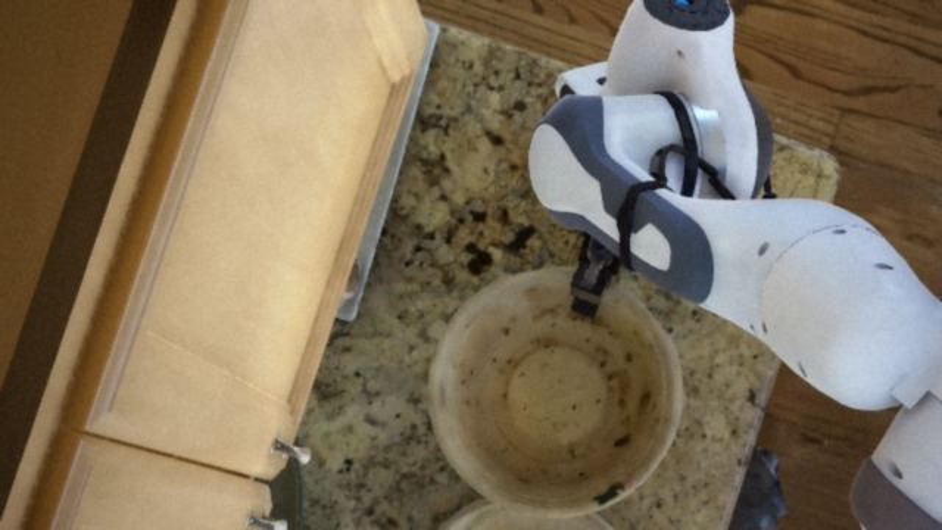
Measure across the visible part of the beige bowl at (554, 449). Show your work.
Actual size: about 20.7 cm
Edge pixels: (465, 302), (643, 481)
Size in the image = sqrt((643 - 465)^2 + (481 - 302)^2) = 252 px
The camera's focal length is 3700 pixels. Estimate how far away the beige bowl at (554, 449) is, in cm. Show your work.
Distance from the camera = focal length * actual size / size in the image = 3700 * 20.7 / 252 = 303.9 cm
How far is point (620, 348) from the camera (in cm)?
308.3
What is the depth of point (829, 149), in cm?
410.1
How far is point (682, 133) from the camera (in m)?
2.752
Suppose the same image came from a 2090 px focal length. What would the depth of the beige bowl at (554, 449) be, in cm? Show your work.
Distance from the camera = focal length * actual size / size in the image = 2090 * 20.7 / 252 = 171.7 cm
